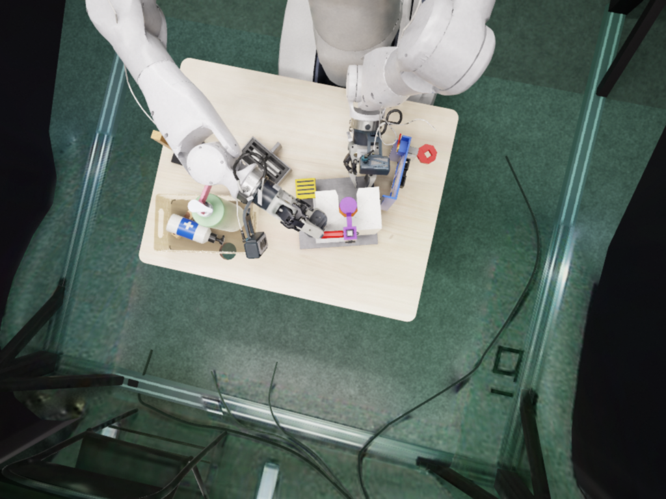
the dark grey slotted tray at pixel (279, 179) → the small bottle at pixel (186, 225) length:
27.5 centimeters
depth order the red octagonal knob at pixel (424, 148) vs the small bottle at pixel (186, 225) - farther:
the small bottle
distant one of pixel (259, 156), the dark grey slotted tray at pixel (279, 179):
the dark grey slotted tray at pixel (279, 179)
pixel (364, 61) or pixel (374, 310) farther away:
pixel (374, 310)
